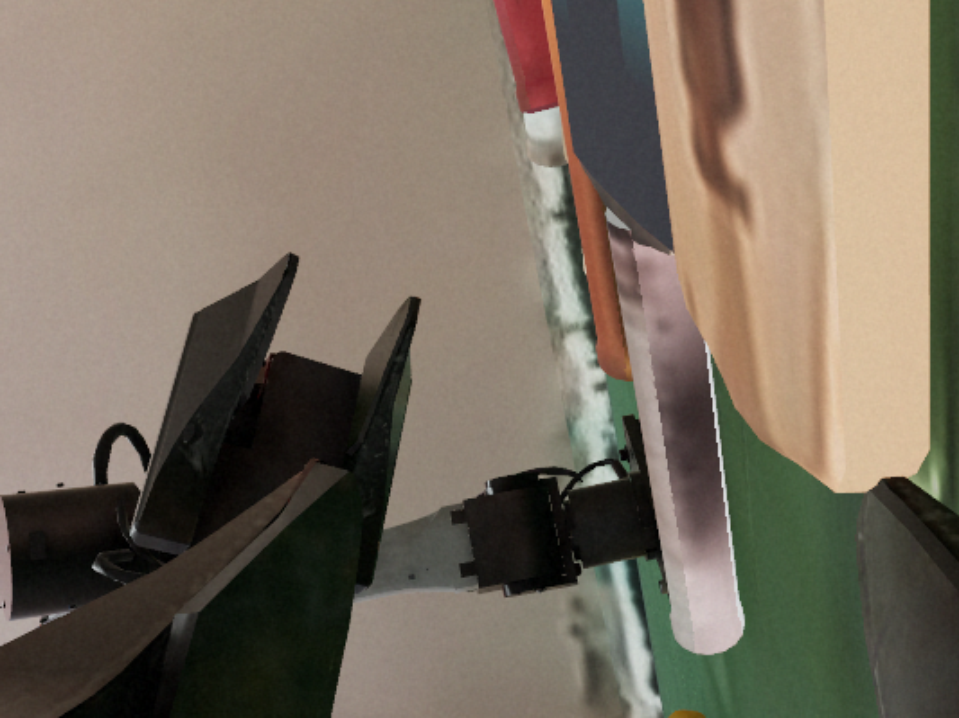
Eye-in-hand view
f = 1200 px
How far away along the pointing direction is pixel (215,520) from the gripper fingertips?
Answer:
Roughly 171 mm
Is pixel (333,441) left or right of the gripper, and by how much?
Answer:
Left by 116 mm
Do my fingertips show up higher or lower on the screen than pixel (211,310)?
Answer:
Lower
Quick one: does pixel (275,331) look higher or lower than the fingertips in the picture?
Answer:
Higher
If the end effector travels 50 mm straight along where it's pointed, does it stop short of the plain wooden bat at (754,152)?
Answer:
Yes
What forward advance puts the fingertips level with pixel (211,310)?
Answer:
Roughly 246 mm
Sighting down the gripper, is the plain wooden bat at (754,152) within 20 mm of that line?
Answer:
No
